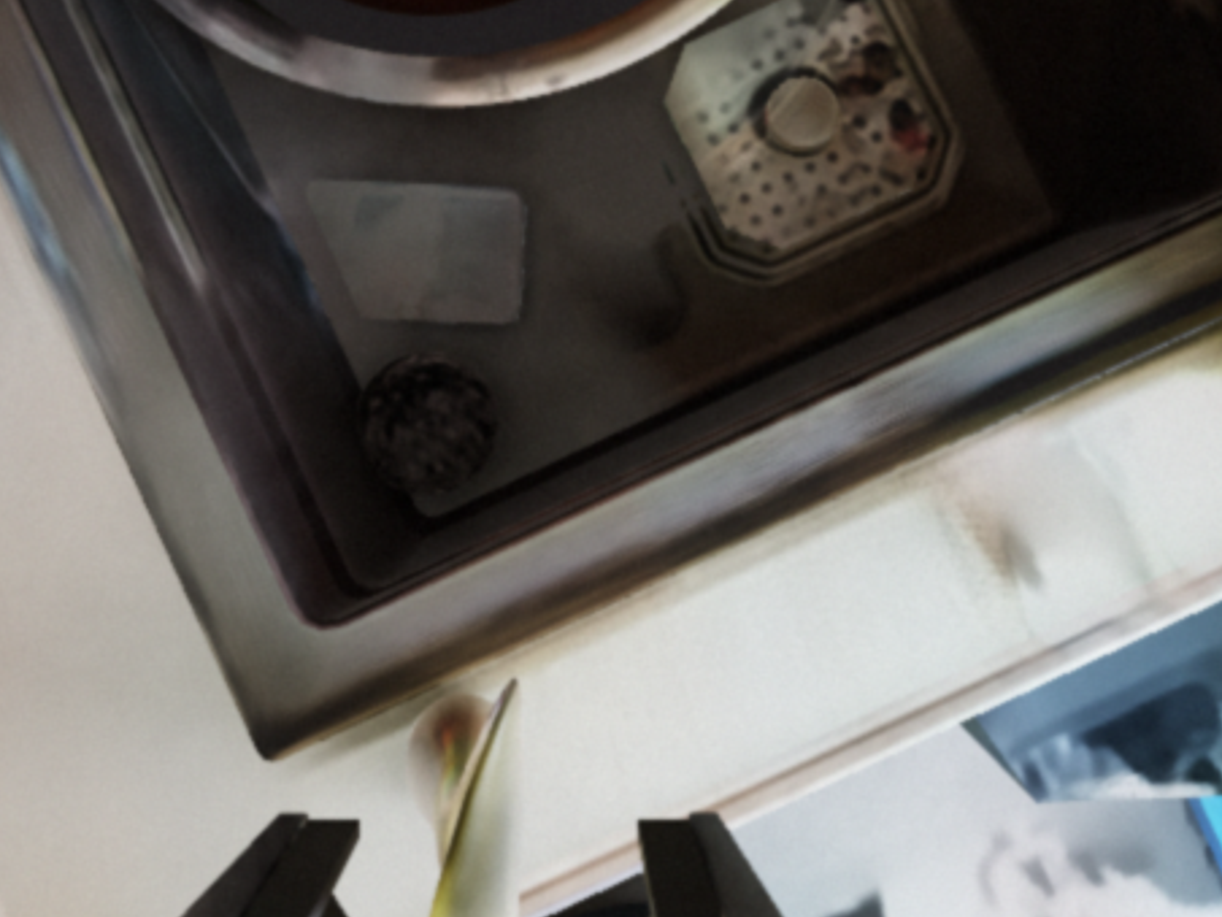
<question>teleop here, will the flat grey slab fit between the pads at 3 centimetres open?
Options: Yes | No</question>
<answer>No</answer>
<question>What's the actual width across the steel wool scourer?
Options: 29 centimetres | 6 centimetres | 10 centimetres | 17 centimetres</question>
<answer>6 centimetres</answer>
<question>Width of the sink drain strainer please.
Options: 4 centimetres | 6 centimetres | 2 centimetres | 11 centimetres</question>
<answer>11 centimetres</answer>
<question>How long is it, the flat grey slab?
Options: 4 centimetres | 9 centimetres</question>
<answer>9 centimetres</answer>
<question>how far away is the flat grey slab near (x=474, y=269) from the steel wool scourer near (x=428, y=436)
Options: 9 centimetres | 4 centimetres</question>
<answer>9 centimetres</answer>
